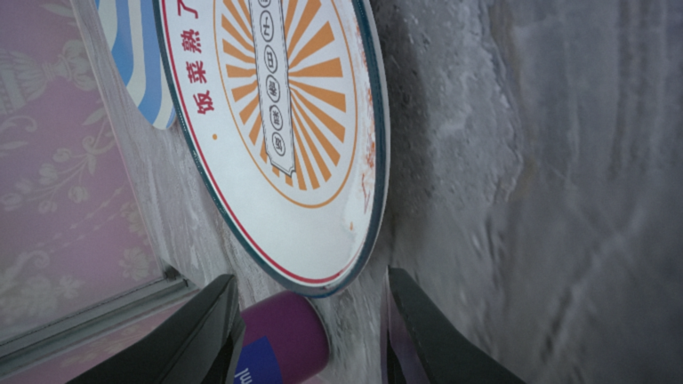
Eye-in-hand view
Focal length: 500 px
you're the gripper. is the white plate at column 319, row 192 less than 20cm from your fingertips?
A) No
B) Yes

B

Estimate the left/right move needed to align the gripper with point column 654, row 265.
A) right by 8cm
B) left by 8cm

A

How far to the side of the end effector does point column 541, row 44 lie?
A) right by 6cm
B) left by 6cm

A

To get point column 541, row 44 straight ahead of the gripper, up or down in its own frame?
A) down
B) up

B

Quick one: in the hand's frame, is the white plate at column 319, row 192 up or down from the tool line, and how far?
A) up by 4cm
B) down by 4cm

B

